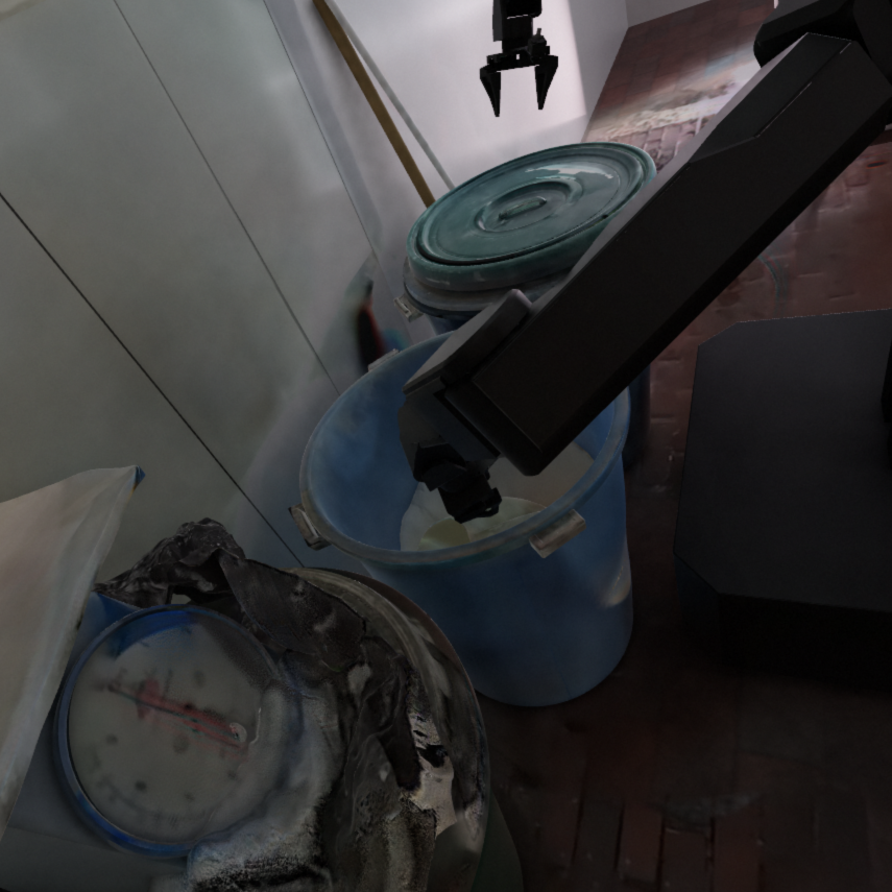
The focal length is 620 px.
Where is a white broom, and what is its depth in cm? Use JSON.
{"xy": [357, 40], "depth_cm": 111.3}
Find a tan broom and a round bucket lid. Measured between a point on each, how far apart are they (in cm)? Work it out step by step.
Tan broom: pixel (340, 35), depth ≈ 112.5 cm
Round bucket lid: pixel (527, 210), depth ≈ 110.2 cm
Gap in the image plane ≈ 46.8 cm
Depth gap = 112.5 - 110.2 = 2.3 cm
Distance = √(gap in the image plane² + depth gap²) = √(46.8² + 2.3²) = 46.9 cm
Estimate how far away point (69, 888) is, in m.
0.517
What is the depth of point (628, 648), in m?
1.078
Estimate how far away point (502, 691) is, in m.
1.031
